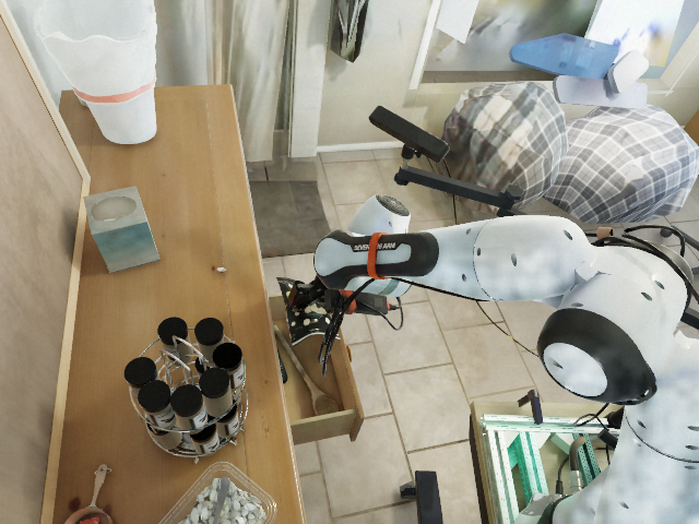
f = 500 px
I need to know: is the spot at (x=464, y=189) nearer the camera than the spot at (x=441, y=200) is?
Yep
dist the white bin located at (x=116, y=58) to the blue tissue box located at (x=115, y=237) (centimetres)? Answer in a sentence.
Measured point to point, the white bin located at (x=116, y=58) and the blue tissue box located at (x=115, y=237) are 40.3 centimeters apart.
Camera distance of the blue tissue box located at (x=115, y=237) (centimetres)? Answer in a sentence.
In this image, the depth of the blue tissue box located at (x=115, y=237) is roughly 103.1 centimeters.
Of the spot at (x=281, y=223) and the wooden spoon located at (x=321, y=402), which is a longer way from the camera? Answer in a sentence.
Ranking the spot at (x=281, y=223) and the wooden spoon located at (x=321, y=402) by depth, the farther comes out as the spot at (x=281, y=223).
